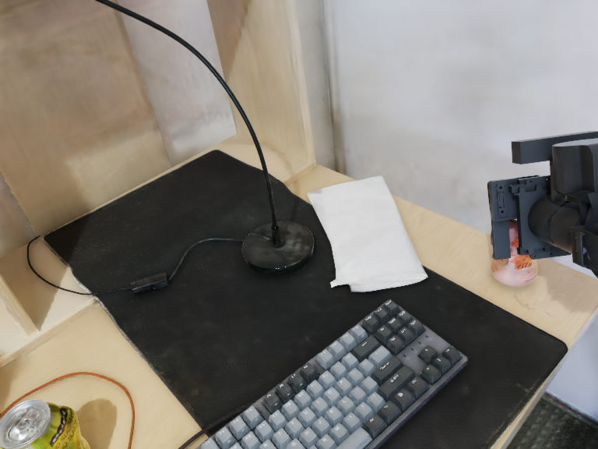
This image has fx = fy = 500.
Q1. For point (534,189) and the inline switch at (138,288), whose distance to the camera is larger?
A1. The inline switch at (138,288), it's more distant.

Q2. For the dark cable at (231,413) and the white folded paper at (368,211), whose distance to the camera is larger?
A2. The white folded paper, it's more distant.

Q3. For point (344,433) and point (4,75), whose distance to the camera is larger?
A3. Point (4,75), it's more distant.

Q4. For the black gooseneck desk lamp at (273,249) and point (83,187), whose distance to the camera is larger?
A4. Point (83,187), it's more distant.

